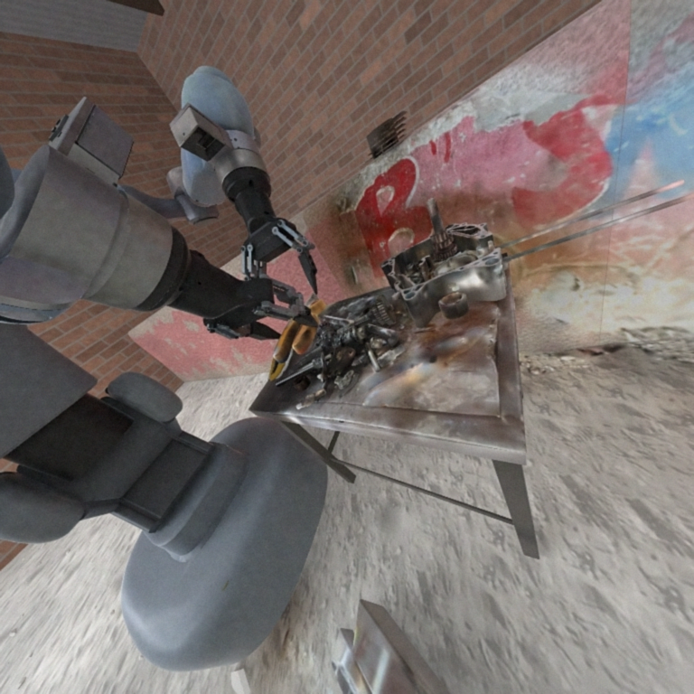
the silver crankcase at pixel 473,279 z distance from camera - 35.1 cm
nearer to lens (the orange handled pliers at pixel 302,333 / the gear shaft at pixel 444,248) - The orange handled pliers
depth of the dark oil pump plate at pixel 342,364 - 39.0 cm
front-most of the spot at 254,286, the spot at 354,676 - The spot at 254,286
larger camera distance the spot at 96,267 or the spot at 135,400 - The spot at 135,400
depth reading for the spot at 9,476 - 35.7 cm
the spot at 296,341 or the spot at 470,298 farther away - The spot at 470,298
